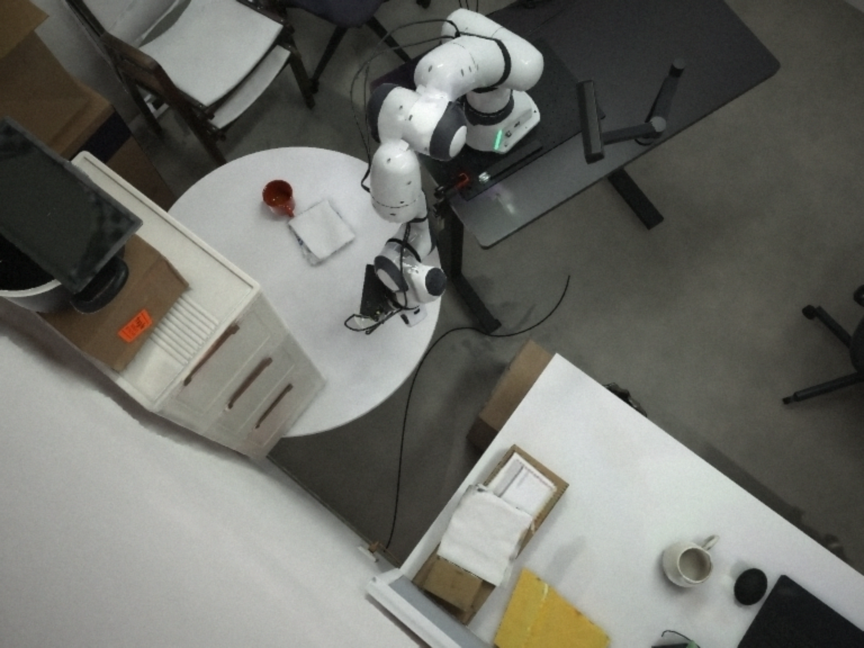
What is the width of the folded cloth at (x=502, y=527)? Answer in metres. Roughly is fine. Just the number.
0.2
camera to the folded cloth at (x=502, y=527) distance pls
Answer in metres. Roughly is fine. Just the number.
1.9
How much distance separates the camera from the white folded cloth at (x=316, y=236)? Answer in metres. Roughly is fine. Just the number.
2.3
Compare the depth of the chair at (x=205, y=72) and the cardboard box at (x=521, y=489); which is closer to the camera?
cardboard box
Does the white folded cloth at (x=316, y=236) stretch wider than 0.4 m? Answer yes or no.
no
